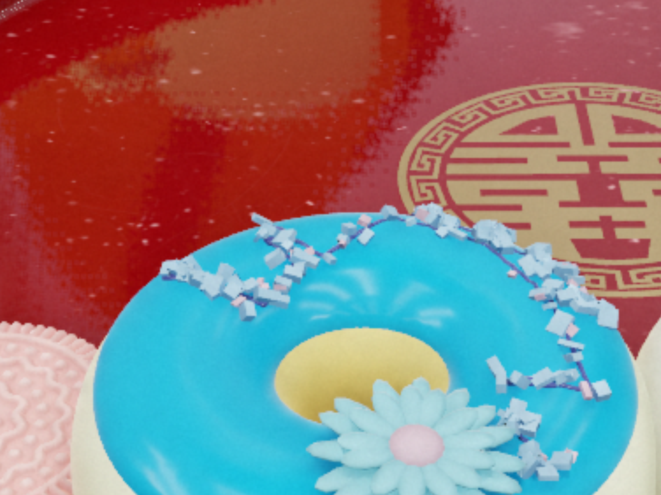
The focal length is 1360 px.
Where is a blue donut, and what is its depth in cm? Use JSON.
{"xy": [482, 413], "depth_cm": 14.0}
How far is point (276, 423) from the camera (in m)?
0.14
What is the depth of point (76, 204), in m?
0.24
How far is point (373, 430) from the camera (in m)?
0.14
